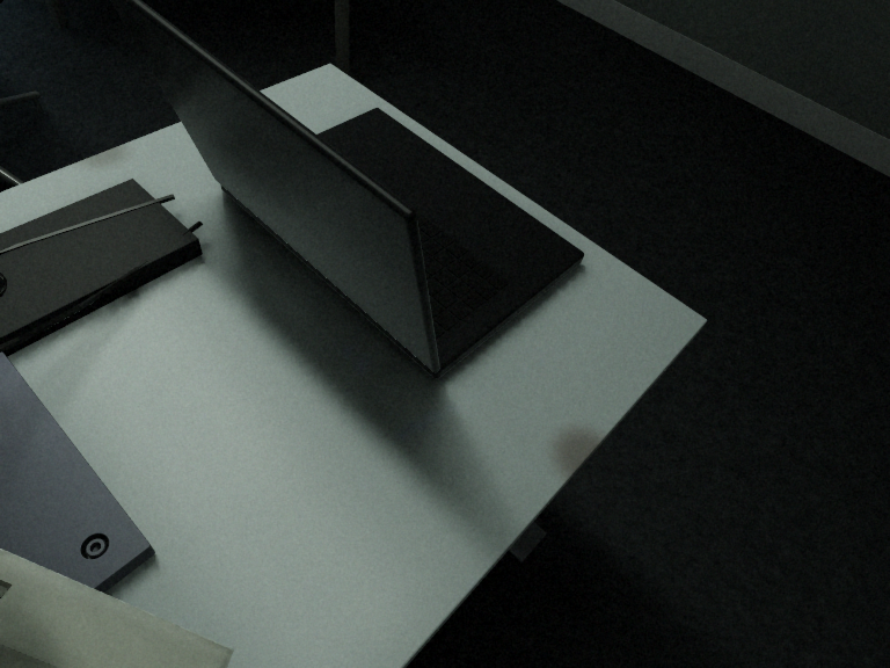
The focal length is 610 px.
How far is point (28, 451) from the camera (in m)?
0.451
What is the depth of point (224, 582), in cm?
42.8
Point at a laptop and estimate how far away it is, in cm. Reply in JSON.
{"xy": [385, 238], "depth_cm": 38.3}
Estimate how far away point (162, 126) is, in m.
1.883
